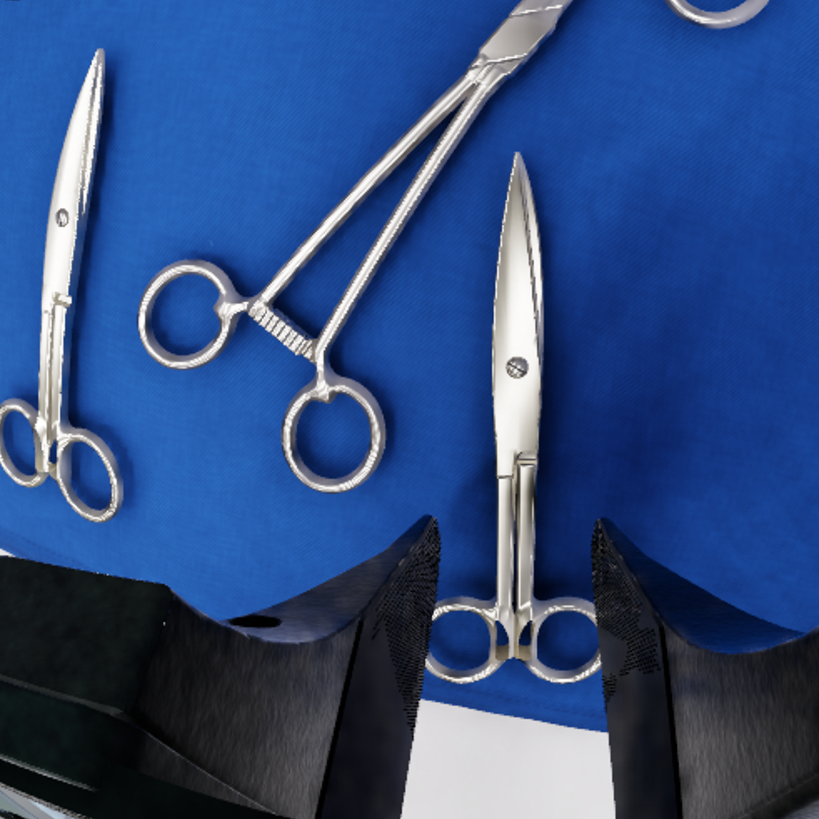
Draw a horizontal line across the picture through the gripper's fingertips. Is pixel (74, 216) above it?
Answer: Yes.
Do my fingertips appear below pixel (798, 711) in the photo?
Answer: No.
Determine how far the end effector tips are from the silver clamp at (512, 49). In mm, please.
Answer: roughly 101 millimeters
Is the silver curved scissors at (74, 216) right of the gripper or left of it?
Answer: For the silver curved scissors at (74, 216), it's left.
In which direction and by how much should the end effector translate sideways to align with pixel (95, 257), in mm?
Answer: It's 112 millimeters to the left.
